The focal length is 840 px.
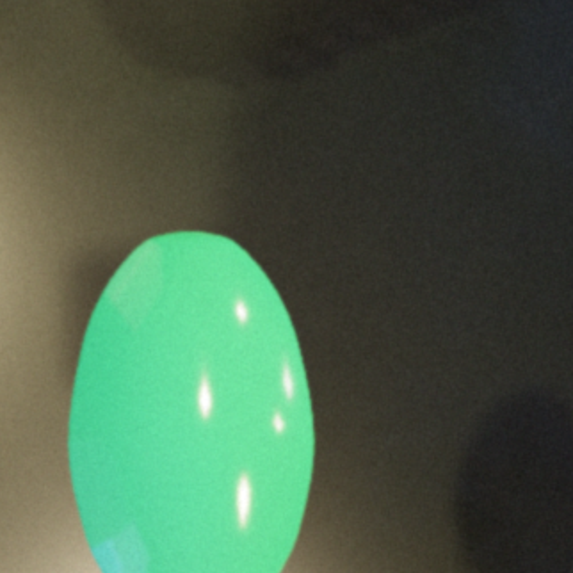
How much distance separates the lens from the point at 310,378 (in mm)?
217

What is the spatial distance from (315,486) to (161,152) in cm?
9.6

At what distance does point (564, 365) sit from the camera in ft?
0.72

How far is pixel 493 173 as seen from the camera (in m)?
0.23

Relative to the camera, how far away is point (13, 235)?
0.22m

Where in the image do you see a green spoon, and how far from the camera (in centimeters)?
[212, 328], 12.1 centimeters

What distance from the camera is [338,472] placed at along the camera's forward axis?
21.4cm

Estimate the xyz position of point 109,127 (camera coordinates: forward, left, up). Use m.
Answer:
(0.225, 0.047, 0.042)

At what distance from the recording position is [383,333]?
0.22m

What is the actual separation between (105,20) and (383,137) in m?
0.08

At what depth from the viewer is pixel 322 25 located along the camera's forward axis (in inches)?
9.02

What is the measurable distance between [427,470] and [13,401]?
10.9cm

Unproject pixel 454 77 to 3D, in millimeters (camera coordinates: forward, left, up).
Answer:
(228, -44, 55)

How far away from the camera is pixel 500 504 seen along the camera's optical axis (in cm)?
21.4
